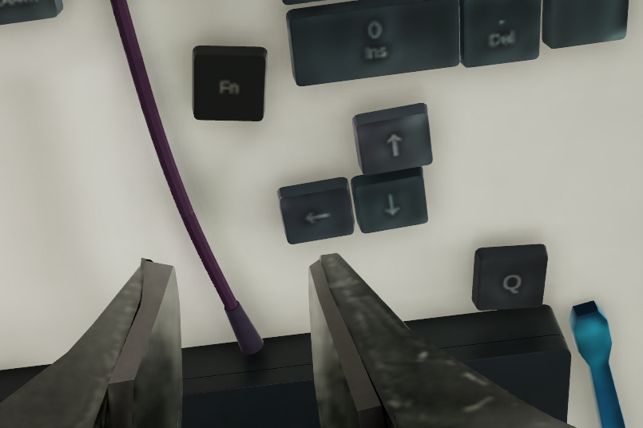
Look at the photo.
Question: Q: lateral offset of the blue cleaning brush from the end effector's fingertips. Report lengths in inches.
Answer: The lateral move that lines the hand up with the blue cleaning brush is 4.0 in right.

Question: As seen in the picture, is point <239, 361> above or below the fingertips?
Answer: Point <239, 361> appears below the fingertips in the picture.

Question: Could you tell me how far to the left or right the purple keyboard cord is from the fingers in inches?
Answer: The arm's lateral step to align the jaws with the purple keyboard cord is 0.5 in left.

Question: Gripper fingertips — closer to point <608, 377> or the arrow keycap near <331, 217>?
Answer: Among point <608, 377> and the arrow keycap near <331, 217>, the end effector's fingertips are closer to the arrow keycap near <331, 217>.

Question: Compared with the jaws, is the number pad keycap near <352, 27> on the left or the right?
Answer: Relative to the end effector, the number pad keycap near <352, 27> falls on the right.

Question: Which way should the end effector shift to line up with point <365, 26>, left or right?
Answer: In the photo, point <365, 26> is found to the right of the gripper.

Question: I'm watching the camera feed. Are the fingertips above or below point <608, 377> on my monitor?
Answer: In the camera image, the fingertips are above point <608, 377>.

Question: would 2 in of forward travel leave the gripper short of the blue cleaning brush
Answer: No.

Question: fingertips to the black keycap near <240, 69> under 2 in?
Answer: No.

